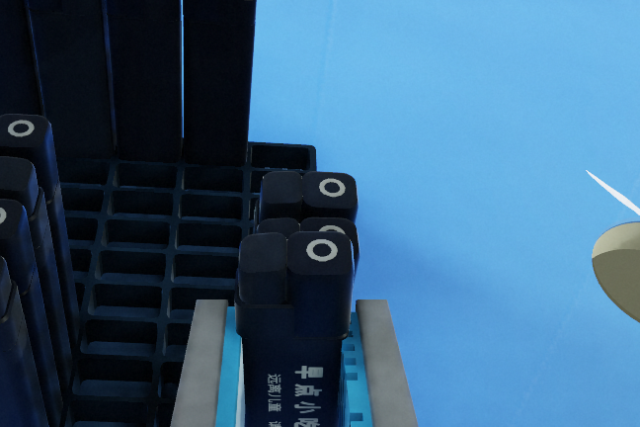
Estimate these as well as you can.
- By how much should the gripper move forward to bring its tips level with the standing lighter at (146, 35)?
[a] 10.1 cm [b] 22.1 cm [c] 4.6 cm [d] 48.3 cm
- a
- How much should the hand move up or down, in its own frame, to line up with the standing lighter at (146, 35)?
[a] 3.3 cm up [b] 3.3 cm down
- a
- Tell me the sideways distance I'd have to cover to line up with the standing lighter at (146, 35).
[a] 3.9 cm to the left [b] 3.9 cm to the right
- a
